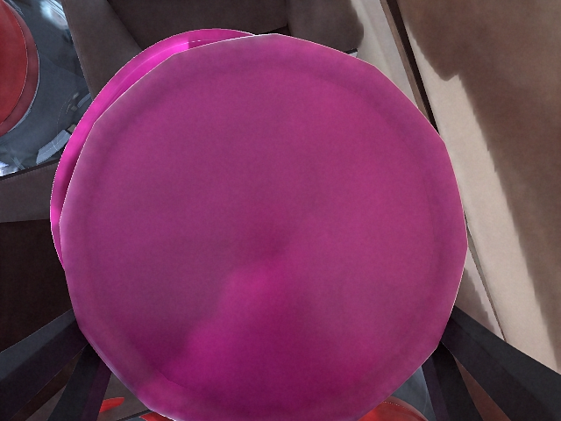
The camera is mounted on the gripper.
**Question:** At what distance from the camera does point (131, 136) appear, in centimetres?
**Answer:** 8.7 centimetres

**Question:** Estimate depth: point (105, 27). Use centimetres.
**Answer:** 27.7 centimetres

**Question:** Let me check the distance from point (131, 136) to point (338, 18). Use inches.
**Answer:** 8.7 inches

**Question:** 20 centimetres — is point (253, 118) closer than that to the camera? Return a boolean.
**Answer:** true

